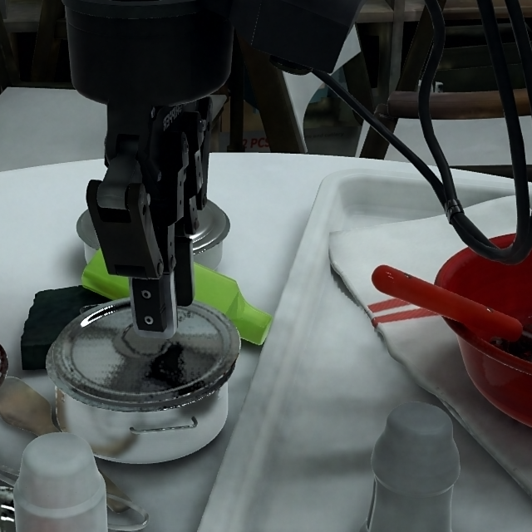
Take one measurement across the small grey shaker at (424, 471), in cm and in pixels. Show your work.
Actual span ≈ 3.8 cm
Endpoints: (370, 464), (458, 476)
Span in the image = √((458 - 370)² + (476 - 464)²) = 89 px
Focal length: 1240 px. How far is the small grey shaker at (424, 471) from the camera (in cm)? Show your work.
Distance = focal length × actual span / span in the image = 1240 × 3.8 / 89 = 52.9 cm
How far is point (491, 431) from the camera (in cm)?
63.8
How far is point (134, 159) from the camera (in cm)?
55.3
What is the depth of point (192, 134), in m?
0.596
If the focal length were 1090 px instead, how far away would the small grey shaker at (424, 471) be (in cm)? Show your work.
Distance = focal length × actual span / span in the image = 1090 × 3.8 / 89 = 46.5 cm
